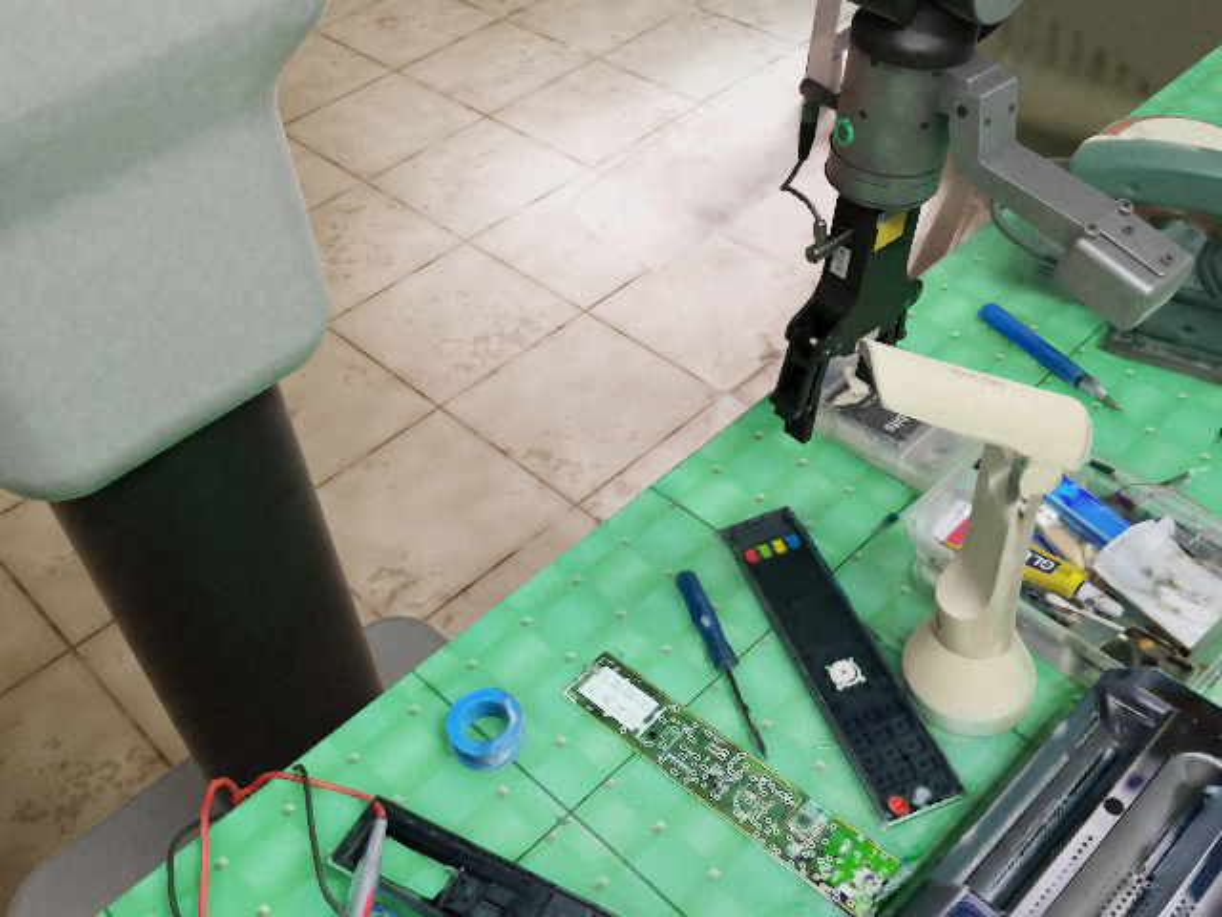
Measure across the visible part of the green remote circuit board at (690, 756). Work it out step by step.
Real size ≈ 19.2 cm
Opposite edges: (577, 676), (882, 893)
Size in the image = sqrt((882 - 577)^2 + (893 - 676)^2) = 374 px
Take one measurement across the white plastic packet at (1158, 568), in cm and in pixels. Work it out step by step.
Real size ≈ 6.5 cm
Opposite edges: (1122, 533), (1214, 624)
Size in the image = sqrt((1214 - 1122)^2 + (624 - 533)^2) = 129 px
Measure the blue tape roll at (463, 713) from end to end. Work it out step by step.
Real size ≈ 4.3 cm
Opposite edges: (479, 688), (493, 769)
Size in the image = sqrt((493 - 479)^2 + (769 - 688)^2) = 82 px
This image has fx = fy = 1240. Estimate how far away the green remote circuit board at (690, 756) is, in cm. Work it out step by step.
Distance from the camera = focal length * real size / size in the image = 1240 * 19.2 / 374 = 63.7 cm
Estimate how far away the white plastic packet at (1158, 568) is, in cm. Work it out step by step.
Distance from the camera = focal length * real size / size in the image = 1240 * 6.5 / 129 = 62.5 cm
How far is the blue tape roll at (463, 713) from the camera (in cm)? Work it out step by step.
Distance from the camera = focal length * real size / size in the image = 1240 * 4.3 / 82 = 65.0 cm
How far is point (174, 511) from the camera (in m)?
0.60
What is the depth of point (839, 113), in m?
0.60
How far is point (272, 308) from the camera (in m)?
0.56
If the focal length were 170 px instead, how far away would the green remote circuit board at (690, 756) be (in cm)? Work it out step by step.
Distance from the camera = focal length * real size / size in the image = 170 * 19.2 / 374 = 8.7 cm
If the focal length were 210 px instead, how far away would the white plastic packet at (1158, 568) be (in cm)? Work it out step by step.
Distance from the camera = focal length * real size / size in the image = 210 * 6.5 / 129 = 10.6 cm
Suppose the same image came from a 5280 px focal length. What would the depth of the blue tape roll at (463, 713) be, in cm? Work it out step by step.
Distance from the camera = focal length * real size / size in the image = 5280 * 4.3 / 82 = 276.9 cm
